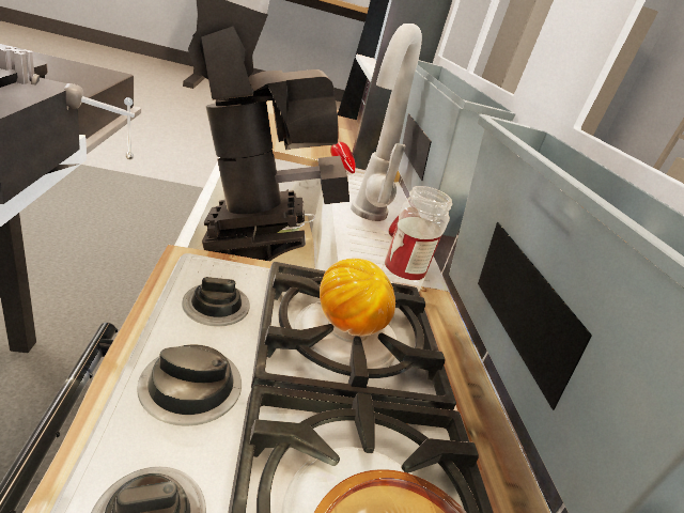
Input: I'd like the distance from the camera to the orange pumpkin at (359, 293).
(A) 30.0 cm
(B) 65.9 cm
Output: (A) 30.0 cm
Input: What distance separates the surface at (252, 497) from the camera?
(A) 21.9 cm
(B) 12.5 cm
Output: (A) 21.9 cm
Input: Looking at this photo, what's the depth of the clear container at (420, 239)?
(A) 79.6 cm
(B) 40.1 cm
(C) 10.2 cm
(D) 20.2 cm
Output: (B) 40.1 cm
